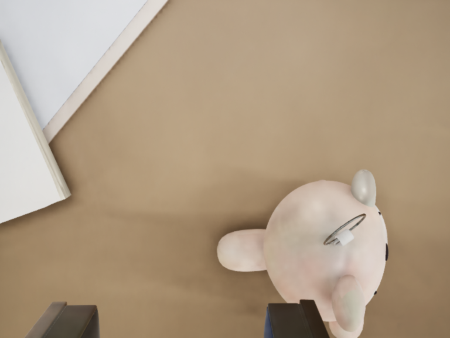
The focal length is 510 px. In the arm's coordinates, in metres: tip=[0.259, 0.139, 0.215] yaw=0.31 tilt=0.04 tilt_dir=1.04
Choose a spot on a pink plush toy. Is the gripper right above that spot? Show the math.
Pink plush toy: pixel (347, 250)
Spot straight below the gripper: (197, 211)
Error right in the image ≈ 0.077 m
Error up in the image ≈ -0.002 m
Image right, in the arm's axes = (cos(yaw), sin(yaw)) = (cos(0.31), sin(0.31)) = (0.952, 0.305)
Image up, in the arm's axes = (-sin(yaw), cos(yaw)) = (-0.305, 0.952)
Move = error right * image right + error up * image up = 0.077 * (0.952, 0.305) + (-0.002) * (-0.305, 0.952) = (0.074, 0.022) m
New position = tip + move = (0.259, 0.139) + (0.074, 0.022) = (0.333, 0.161) m
Distance to move = sqrt(0.074^2 + 0.022^2) = 0.077 m
Lined up (within 0.02 m)? 0.077 >= 0.02, so no
